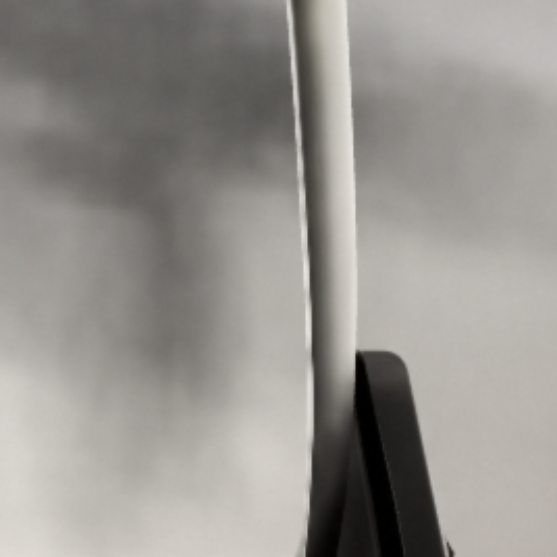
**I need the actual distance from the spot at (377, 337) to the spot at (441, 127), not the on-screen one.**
Around 4.7 centimeters.

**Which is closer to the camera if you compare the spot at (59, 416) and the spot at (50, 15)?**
Should be the spot at (50, 15).

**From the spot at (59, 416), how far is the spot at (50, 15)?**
I'd say 8.9 centimeters.

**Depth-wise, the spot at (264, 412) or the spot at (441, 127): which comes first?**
The spot at (441, 127) is nearer.

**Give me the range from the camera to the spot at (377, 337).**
Estimated at 20.1 centimeters.

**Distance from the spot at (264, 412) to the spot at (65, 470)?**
I get 4.1 centimeters.

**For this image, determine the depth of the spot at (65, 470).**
Its depth is about 22.7 centimeters.

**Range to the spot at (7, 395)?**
Looks like 20.7 centimeters.

